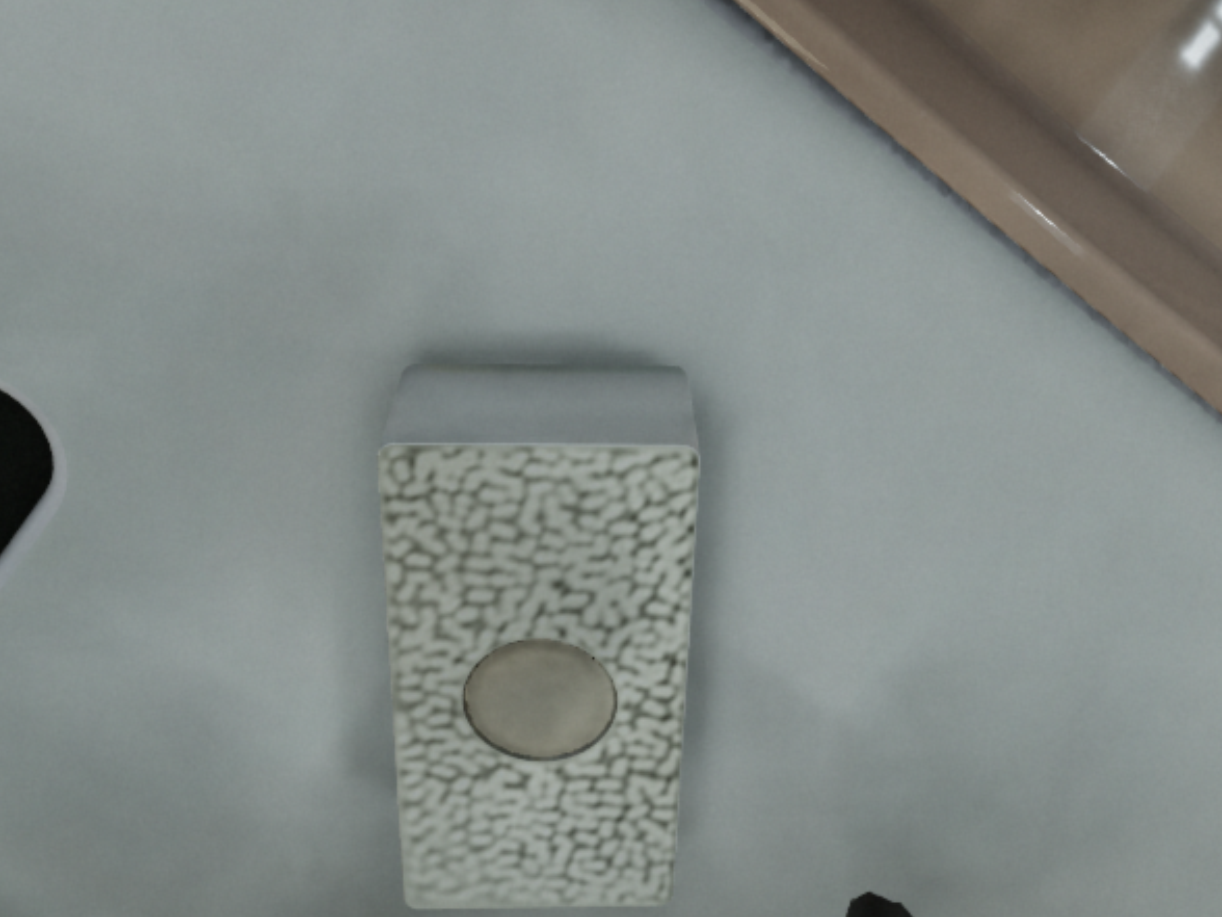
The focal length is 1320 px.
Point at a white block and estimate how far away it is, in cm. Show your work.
Location: (551, 468)
Edge pixels: (388, 636), (689, 636)
Size in the image = 689 - 388 = 301 px
Actual size ≈ 3.6 cm
Depth = focal length * actual size / size in the image = 1320 * 3.6 / 301 = 15.8 cm
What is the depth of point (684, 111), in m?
0.15
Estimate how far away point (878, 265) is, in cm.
16.2
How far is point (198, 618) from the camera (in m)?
0.18
